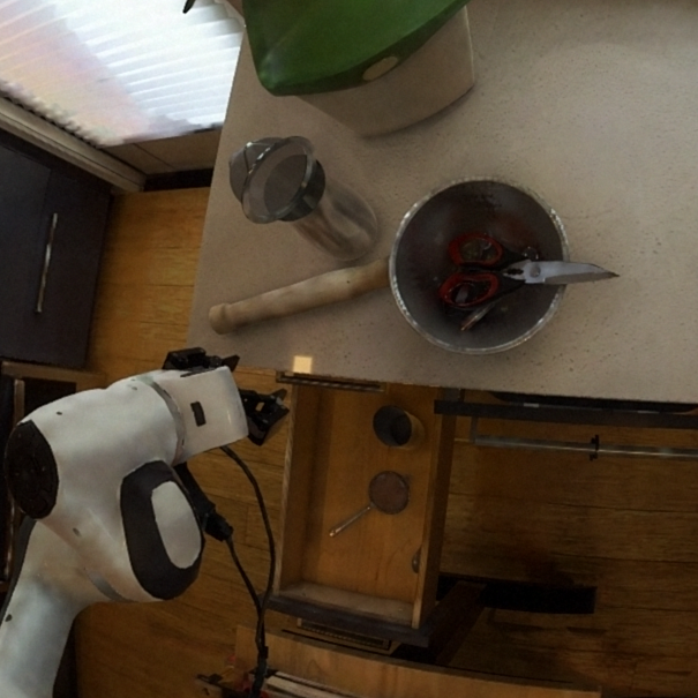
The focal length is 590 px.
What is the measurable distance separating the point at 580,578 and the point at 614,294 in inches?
42.64

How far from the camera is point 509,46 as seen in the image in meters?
0.703

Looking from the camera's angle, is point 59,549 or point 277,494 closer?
point 59,549

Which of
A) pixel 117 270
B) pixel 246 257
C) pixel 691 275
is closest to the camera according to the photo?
pixel 691 275

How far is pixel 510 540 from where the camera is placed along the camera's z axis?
59.04 inches

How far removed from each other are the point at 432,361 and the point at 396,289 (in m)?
0.109

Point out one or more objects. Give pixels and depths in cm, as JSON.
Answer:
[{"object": "white bin", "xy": [336, 17], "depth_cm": 54.7}, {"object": "wooden rolling pin", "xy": [262, 308], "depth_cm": 75.5}]

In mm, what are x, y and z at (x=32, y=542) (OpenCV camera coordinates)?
(-268, 169, 438)

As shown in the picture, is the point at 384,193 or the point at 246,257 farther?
the point at 246,257

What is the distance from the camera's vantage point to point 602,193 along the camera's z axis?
0.642 m

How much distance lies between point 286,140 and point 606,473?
1.259 metres

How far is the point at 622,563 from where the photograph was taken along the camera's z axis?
1.378 meters

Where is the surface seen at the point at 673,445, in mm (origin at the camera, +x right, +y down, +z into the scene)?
(834, 264, 1365)

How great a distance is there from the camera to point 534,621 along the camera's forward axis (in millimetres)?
1445

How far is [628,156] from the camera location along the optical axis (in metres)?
0.633

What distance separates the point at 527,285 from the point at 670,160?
0.780ft

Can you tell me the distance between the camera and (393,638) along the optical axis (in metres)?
0.873

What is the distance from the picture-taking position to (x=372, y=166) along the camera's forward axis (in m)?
0.759
